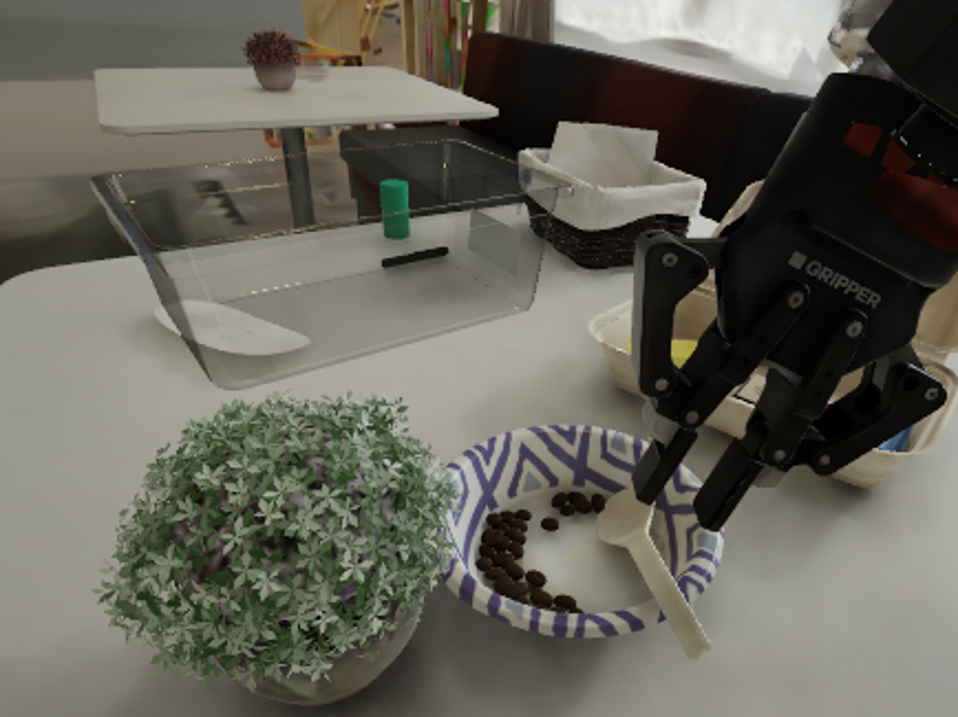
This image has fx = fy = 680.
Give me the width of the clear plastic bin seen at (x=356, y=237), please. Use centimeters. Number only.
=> 29.4
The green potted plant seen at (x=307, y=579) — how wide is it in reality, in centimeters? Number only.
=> 11.3
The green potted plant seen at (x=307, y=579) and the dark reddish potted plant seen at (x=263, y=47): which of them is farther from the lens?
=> dark reddish potted plant
